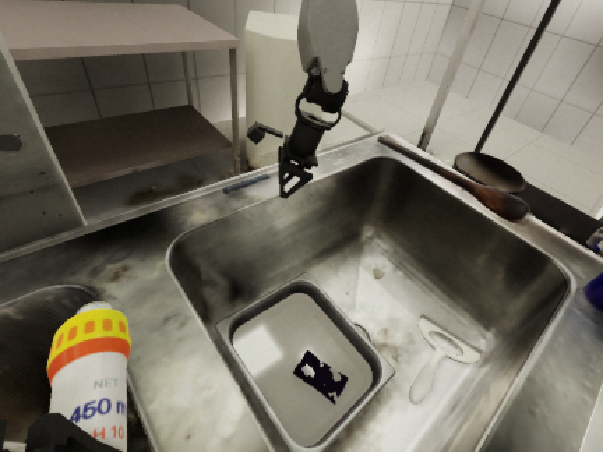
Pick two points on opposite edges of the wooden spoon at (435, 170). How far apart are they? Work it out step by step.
Real span ≈ 43.6 cm
Edge pixels: (377, 141), (527, 216)
Span in pixels = sqrt((527 - 377)^2 + (216 - 141)^2) = 168 px
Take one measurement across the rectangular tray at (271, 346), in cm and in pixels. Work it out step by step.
Real span ≈ 32.3 cm
Edge pixels: (269, 291), (350, 423)
Span in pixels = sqrt((350 - 269)^2 + (423 - 291)^2) = 155 px
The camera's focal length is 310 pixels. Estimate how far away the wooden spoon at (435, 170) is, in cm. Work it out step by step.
Distance from the camera = focal length * real span / span in pixels = 310 * 43.6 / 168 = 80.5 cm
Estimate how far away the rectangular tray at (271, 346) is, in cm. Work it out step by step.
Distance from the camera = focal length * real span / span in pixels = 310 * 32.3 / 155 = 64.6 cm
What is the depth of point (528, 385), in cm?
45.3
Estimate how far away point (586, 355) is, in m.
0.507
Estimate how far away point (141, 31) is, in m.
1.406
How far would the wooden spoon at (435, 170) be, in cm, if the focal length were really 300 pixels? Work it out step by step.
Distance from the camera = focal length * real span / span in pixels = 300 * 43.6 / 168 = 77.9 cm
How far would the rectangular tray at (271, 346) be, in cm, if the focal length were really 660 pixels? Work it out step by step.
Distance from the camera = focal length * real span / span in pixels = 660 * 32.3 / 155 = 137.5 cm
